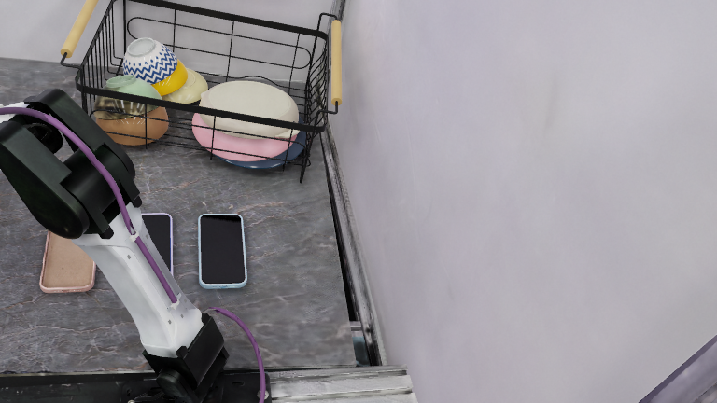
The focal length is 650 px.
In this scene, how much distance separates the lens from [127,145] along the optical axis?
1.175 m

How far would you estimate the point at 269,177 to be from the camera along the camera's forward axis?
1.236 m

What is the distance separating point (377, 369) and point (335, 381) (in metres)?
0.070

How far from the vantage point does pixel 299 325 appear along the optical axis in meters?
1.028

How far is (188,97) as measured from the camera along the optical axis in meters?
1.285

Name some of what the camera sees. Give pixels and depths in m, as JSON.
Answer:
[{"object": "black phone", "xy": [227, 232], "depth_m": 1.107}, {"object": "light blue phone case", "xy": [234, 284], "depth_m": 1.039}, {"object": "blue plate", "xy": [270, 163], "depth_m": 1.209}, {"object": "black wire basket", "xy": [69, 50], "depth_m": 1.054}]

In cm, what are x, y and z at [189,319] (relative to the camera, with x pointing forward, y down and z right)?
(77.7, 14.1, -20.2)

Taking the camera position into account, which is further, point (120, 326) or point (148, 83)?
point (148, 83)

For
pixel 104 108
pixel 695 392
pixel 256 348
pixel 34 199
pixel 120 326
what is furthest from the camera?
pixel 104 108

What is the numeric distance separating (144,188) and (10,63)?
42.7 centimetres

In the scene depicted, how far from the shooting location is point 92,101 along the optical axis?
1.274 m

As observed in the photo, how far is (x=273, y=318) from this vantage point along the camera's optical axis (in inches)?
40.39

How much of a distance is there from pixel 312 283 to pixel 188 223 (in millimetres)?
238

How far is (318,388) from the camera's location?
0.959 metres

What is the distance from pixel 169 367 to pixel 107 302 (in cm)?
25.1

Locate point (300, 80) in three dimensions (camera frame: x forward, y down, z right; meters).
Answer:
(1.493, -0.277, -0.134)

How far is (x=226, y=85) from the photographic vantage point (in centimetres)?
129.3

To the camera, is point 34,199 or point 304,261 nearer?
point 34,199
